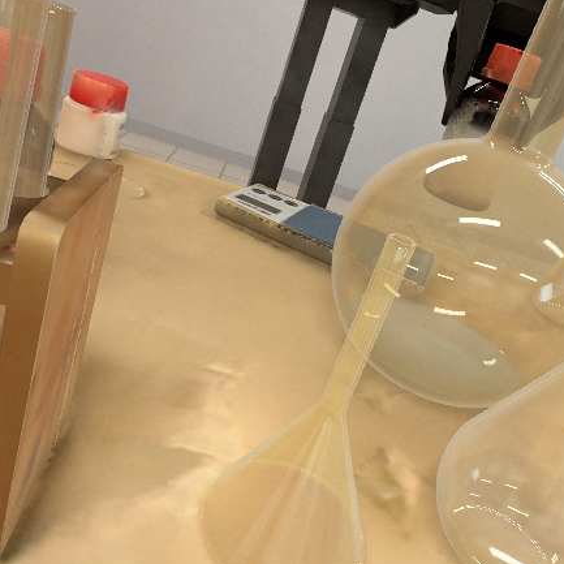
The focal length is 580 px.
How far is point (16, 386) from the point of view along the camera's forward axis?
121 mm

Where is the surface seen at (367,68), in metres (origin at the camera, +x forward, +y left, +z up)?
(0.914, -0.140, 0.348)

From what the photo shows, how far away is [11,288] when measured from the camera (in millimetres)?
111

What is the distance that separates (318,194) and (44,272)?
0.909 meters

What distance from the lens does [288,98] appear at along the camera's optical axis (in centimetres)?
93.0

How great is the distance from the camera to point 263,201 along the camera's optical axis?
418mm

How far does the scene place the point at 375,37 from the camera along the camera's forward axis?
2.931ft

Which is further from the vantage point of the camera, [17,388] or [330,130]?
[330,130]

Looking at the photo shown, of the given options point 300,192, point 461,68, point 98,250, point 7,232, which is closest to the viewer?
point 7,232

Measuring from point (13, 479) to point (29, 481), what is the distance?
2.2 centimetres

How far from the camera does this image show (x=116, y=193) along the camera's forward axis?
0.155 m

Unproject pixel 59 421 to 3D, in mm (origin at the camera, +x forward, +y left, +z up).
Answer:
(173, 64, -40)

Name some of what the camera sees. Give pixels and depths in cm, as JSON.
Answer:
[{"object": "clear funnel", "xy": [271, 498], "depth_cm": 15.6}, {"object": "white jar", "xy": [76, 129], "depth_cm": 41.5}]

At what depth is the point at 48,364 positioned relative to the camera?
0.436ft

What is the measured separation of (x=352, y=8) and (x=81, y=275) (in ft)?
2.833

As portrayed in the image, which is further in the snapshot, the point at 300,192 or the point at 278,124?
the point at 300,192

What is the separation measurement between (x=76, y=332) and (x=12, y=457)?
0.123 ft

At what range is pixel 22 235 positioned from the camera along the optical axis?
10.7 centimetres
